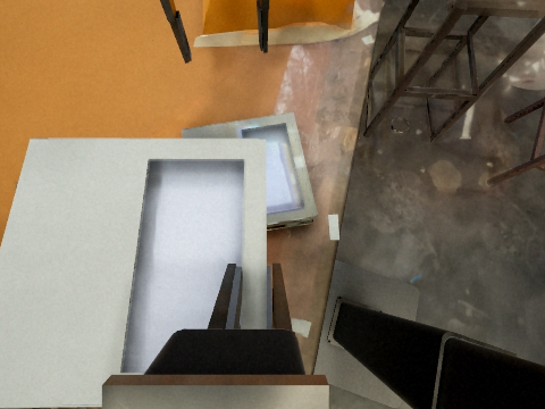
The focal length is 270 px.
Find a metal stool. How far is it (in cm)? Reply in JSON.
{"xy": [543, 10], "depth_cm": 80.6}
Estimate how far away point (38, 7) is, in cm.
40.4
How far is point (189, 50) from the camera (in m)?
0.278
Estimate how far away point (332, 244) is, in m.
0.307
